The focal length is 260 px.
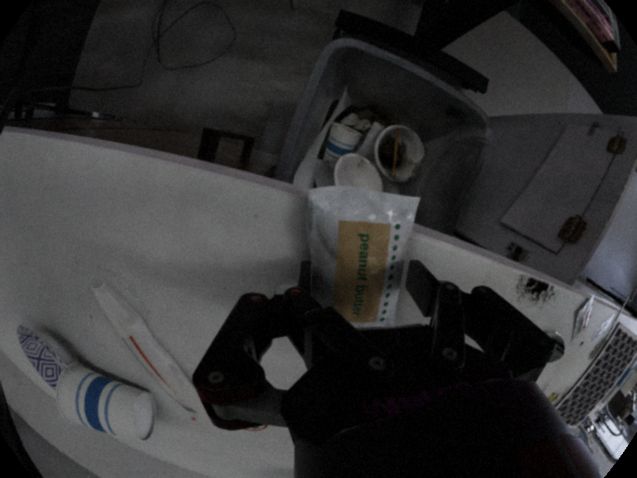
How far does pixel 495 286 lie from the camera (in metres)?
0.185

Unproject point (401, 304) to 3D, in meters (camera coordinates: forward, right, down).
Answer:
(0.185, 0.063, 0.050)

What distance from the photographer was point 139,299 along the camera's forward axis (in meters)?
0.179

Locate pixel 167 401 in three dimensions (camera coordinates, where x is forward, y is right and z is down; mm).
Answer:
(231, -183, 197)

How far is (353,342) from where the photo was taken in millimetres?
80

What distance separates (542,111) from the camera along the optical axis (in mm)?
875

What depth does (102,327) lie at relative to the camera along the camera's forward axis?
19.2 cm

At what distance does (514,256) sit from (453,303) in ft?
1.284

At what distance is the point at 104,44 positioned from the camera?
2.282 feet

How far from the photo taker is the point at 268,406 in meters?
0.067

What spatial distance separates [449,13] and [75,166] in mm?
810

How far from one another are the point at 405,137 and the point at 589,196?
19.56 inches

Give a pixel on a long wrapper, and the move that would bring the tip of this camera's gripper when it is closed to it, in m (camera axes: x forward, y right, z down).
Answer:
(158, 358), offset (0.019, -0.179, 0.091)

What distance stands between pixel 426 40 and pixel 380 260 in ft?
2.834

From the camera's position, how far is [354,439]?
0.038 metres

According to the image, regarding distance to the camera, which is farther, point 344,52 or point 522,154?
point 522,154

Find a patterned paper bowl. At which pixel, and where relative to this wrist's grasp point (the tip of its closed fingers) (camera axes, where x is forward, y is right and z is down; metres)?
[59, 360], offset (-0.005, -0.335, 0.124)

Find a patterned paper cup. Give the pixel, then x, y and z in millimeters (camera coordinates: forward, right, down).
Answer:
(74, 390), at (158, -278, 172)

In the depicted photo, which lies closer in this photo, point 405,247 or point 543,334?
point 543,334
